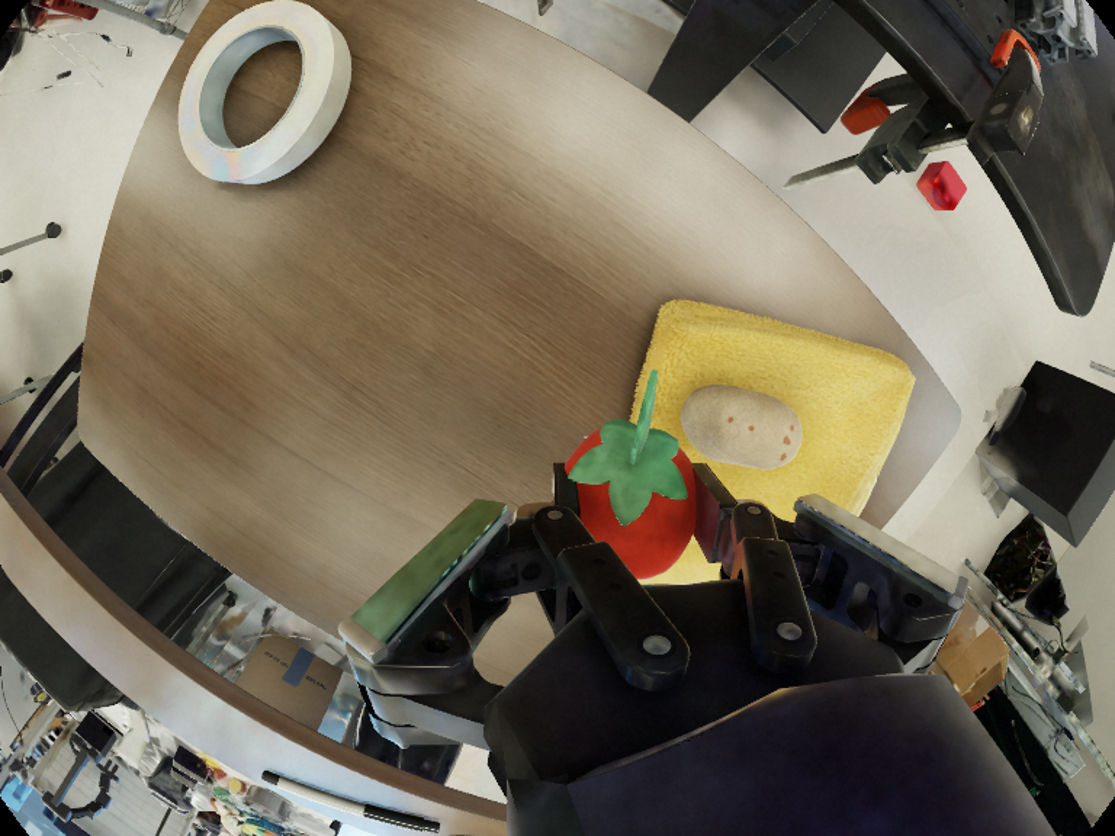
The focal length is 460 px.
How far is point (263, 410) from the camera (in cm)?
26.1
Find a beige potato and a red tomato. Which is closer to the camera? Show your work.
Beige potato: at (760, 418), depth: about 20.3 cm
Red tomato: at (616, 507), depth: about 14.1 cm
Comparison: 14.1 < 20.3
Closer: red tomato
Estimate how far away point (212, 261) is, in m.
0.23
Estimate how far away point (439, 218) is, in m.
0.22
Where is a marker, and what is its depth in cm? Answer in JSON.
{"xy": [343, 803], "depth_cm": 21.9}
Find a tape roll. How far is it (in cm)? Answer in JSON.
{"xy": [244, 38], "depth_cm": 15.9}
